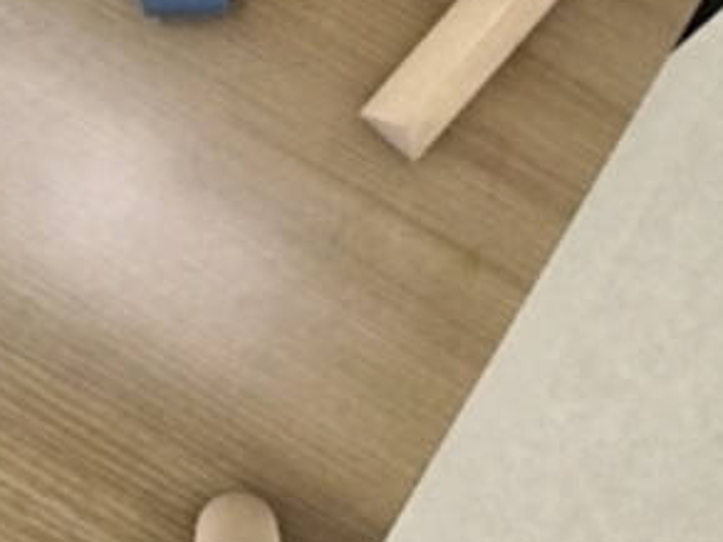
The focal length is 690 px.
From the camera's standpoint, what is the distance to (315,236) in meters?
0.25

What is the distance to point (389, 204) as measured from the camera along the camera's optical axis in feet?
0.83

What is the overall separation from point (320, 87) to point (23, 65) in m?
0.10

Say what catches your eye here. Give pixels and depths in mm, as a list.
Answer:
- cream triangular block [429, 102]: 234 mm
- upright cylinder [231, 520]: 218 mm

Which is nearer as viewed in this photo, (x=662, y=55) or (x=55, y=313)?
(x=55, y=313)

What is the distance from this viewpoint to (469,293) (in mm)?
261

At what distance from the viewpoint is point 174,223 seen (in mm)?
238

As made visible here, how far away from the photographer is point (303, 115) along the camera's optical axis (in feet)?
0.81

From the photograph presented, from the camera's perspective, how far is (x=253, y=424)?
24.6 cm

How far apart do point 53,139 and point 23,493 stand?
0.13 metres

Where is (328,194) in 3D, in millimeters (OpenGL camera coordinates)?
(-14, 27, -249)

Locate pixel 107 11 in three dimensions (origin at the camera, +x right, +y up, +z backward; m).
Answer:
(-0.090, 0.091, -0.231)

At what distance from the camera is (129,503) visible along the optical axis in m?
0.24

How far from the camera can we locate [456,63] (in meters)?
0.23

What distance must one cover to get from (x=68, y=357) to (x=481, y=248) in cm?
15.3

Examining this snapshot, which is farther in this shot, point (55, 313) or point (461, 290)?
point (461, 290)

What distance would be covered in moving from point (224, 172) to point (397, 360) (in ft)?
0.30
